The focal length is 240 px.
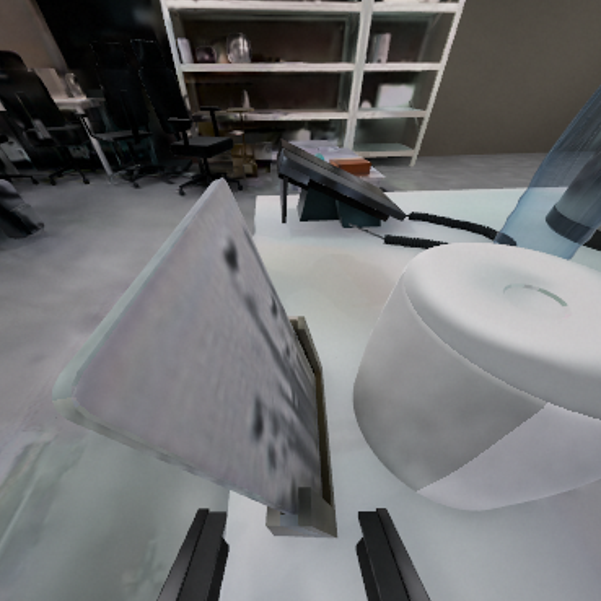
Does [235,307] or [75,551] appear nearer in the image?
[235,307]

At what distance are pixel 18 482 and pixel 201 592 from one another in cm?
121.2

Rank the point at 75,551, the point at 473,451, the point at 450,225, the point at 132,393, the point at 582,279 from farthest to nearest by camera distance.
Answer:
the point at 75,551 → the point at 450,225 → the point at 582,279 → the point at 473,451 → the point at 132,393

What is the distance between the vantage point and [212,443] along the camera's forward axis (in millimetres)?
46

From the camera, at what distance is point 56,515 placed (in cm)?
64.7

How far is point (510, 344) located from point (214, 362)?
0.310 feet

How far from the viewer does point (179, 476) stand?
74.0 cm

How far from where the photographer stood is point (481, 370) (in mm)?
77

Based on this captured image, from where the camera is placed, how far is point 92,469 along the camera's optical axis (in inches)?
29.09

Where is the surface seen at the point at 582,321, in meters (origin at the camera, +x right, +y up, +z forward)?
(0.101, -0.009, 0.093)

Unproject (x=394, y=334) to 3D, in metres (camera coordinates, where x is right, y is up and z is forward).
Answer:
(0.041, -0.016, 0.108)

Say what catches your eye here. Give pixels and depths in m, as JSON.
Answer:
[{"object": "desk telephone", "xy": [311, 197], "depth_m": 0.381}, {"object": "white paper roll", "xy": [579, 383], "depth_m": 0.073}, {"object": "grey-beige holder", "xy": [282, 523], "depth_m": 0.078}, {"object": "black coiled phone cord", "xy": [468, 225], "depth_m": 0.377}]

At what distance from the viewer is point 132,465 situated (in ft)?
2.481

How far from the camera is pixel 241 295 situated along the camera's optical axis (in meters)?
0.078

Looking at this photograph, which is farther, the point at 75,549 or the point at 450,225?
the point at 75,549

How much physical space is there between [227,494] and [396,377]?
885 mm

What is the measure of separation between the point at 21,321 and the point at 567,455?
6.506 feet

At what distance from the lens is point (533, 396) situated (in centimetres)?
7.0
